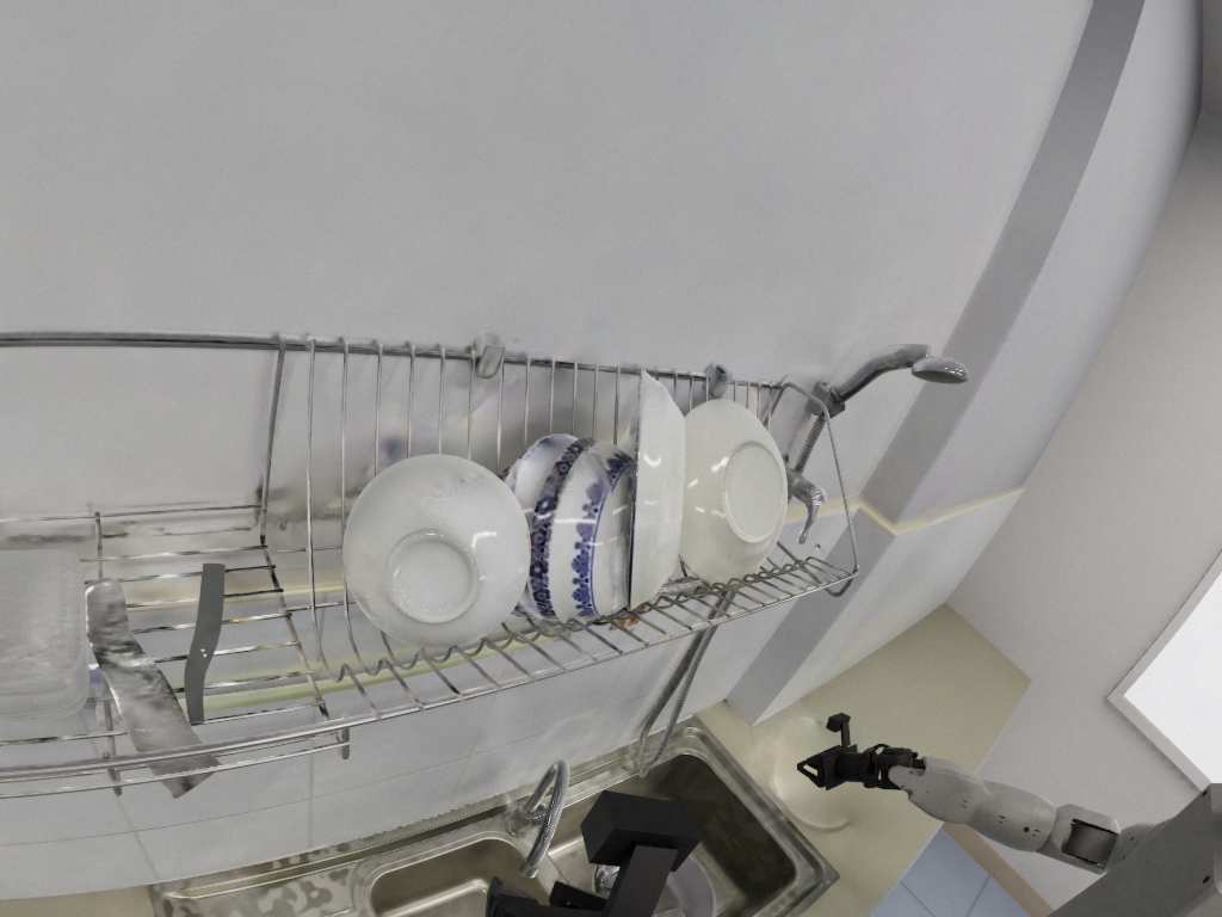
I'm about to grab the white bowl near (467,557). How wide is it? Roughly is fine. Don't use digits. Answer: Thirteen centimetres.
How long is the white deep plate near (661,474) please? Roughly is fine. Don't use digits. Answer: Seventeen centimetres.
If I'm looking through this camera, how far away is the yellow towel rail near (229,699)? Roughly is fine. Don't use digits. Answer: Forty-six centimetres.
